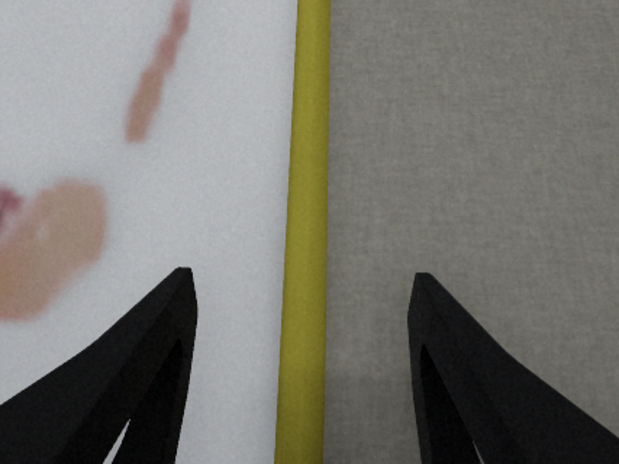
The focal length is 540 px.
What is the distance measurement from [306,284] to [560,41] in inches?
4.61

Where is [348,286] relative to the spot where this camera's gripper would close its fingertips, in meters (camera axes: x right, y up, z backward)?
(0.012, -0.002, -0.028)

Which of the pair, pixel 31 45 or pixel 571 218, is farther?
pixel 31 45

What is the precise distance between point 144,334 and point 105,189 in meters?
0.089

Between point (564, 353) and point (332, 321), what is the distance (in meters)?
0.059

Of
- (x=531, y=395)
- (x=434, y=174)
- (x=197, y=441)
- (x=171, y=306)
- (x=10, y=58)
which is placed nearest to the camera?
(x=531, y=395)

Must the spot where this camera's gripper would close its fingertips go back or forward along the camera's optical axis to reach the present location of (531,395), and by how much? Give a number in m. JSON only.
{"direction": "back", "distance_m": 0.045}

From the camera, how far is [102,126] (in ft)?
0.553

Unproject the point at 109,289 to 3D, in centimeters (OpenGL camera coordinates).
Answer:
(-5.5, -1.6, -14.8)

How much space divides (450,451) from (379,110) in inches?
4.03

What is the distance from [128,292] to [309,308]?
0.167 feet

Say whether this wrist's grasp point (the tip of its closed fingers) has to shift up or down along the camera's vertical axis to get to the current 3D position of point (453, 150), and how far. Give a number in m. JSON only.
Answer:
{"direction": "up", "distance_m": 0.037}

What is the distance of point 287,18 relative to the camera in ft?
0.622

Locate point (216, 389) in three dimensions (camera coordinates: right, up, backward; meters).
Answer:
(-0.024, -0.041, -0.140)

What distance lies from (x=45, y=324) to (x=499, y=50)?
160mm

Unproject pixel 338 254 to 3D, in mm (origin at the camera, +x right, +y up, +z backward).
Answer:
(8, -6, -148)

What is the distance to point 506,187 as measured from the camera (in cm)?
15.5

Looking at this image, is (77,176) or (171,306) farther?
(77,176)

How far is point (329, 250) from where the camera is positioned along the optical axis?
0.488 ft

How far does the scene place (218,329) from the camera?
0.146 metres

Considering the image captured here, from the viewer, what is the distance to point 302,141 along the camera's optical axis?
160 mm

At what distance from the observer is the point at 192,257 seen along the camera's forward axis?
15.3 centimetres

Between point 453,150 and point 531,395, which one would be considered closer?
point 531,395

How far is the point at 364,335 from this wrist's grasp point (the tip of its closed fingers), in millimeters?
31

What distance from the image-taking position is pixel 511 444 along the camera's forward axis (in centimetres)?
6.3

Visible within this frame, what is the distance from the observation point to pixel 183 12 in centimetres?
18.8

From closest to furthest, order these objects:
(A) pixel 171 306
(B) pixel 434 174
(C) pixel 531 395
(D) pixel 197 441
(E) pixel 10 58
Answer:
(C) pixel 531 395 → (A) pixel 171 306 → (D) pixel 197 441 → (B) pixel 434 174 → (E) pixel 10 58
